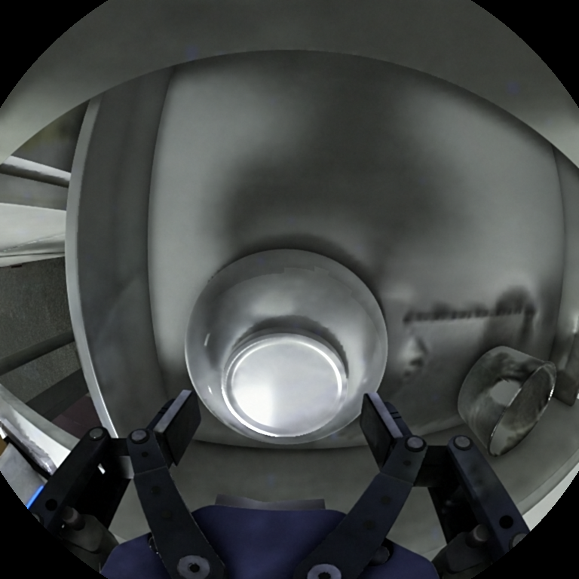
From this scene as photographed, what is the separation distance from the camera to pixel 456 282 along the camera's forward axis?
0.164 meters

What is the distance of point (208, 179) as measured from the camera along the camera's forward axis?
154 millimetres

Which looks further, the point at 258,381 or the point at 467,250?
the point at 467,250

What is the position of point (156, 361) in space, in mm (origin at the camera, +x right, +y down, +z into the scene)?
(-114, 61, 173)

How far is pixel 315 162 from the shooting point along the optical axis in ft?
0.499

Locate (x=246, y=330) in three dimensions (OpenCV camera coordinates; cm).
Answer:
(-2.4, 2.3, 12.8)

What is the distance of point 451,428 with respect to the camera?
0.185 metres

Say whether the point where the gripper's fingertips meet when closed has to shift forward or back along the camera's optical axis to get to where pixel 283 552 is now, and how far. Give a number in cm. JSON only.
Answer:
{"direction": "back", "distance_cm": 9.3}

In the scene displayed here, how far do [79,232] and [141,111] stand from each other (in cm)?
11.3

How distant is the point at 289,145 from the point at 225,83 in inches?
3.49

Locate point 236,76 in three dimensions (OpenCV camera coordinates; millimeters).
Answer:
(-45, -182, 139)

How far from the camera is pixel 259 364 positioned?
123 millimetres

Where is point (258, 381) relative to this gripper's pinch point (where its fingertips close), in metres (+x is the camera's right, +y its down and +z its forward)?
(-0.012, -0.008, 0.003)

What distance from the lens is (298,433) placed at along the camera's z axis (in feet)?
0.423

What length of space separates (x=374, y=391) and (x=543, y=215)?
0.949 ft

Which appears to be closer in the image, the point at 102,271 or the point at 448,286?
the point at 102,271

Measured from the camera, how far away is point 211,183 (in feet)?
0.507

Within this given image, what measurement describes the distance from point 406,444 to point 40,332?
1.902m

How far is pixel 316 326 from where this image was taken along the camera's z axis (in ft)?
0.417

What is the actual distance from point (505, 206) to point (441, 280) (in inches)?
4.64

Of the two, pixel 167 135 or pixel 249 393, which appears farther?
pixel 167 135

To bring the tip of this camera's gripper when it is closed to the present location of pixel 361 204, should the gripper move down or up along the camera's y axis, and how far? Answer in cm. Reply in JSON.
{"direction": "up", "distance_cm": 12.1}

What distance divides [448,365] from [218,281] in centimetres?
20.8

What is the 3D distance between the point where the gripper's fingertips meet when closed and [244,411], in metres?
0.027

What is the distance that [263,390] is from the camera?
0.413 feet
